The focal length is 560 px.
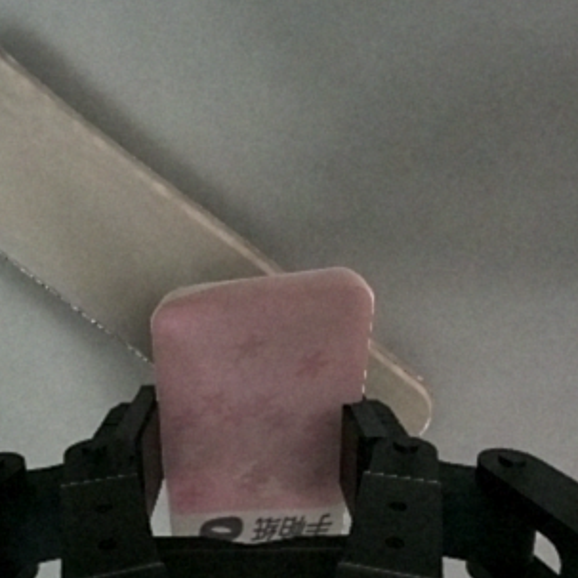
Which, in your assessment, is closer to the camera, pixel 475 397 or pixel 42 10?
pixel 42 10

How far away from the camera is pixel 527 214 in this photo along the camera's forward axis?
20.5 cm

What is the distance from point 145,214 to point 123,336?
3.9cm

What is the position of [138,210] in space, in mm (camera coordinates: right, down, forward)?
(-45, -23, 165)

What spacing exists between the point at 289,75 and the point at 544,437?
165 mm

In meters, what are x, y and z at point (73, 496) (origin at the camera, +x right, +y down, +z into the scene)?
(-0.033, 0.032, 0.079)

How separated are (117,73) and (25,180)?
50 millimetres

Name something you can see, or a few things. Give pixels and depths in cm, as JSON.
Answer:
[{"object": "pink tissue pack", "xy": [264, 392], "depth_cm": 13.3}]

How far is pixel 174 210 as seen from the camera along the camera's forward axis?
0.166m

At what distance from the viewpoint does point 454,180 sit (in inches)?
7.92

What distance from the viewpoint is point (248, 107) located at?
19.2 centimetres

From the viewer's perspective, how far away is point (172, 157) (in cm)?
19.2

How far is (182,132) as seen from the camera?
191 millimetres

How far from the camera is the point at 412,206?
20.2 centimetres

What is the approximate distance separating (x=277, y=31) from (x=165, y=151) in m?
0.053

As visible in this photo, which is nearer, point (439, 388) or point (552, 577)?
point (552, 577)

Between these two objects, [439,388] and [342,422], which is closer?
[342,422]

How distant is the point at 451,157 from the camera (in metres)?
0.200
